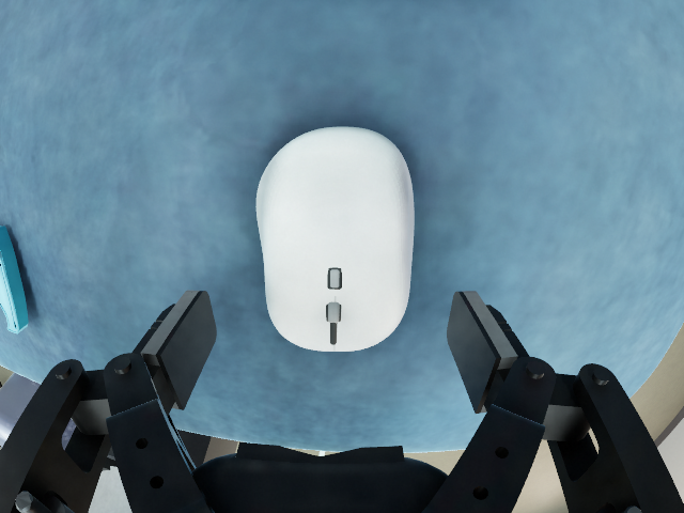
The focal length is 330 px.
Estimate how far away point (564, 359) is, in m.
0.177
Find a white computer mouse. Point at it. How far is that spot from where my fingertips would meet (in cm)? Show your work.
Where the fingertips would meet: at (330, 305), depth ≈ 11.8 cm
White computer mouse: at (331, 220), depth ≈ 10.1 cm
Ahead = object depth - fingertip depth = 10.1 - 11.8 = -1.7 cm
Right of the fingertips ≈ 0.1 cm
Down from the fingertips ≈ -2.9 cm
Total distance = √(ahead² + right² + down²) = √((-1.7)² + 0.1² + (-2.9)²) = 3.4 cm
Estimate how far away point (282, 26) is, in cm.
10.1
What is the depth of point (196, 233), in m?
0.138
